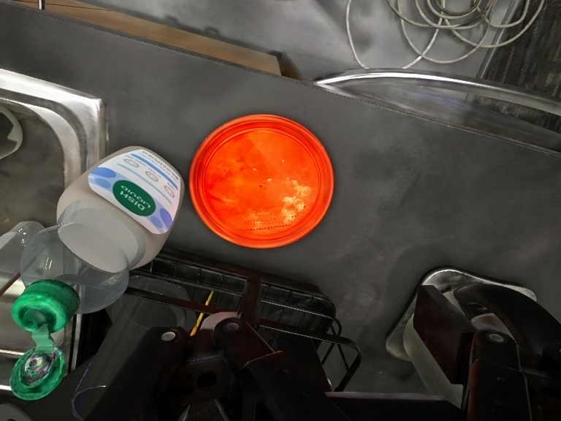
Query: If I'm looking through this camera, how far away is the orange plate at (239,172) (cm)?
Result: 39.1 centimetres
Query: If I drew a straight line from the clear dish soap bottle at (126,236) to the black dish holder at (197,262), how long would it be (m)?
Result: 0.139 metres
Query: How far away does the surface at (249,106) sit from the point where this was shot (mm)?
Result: 364 millimetres
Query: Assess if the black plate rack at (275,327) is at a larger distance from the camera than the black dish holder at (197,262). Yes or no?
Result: No
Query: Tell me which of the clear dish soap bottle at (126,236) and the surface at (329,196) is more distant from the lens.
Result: The surface at (329,196)
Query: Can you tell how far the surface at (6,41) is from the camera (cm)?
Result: 33.1 centimetres
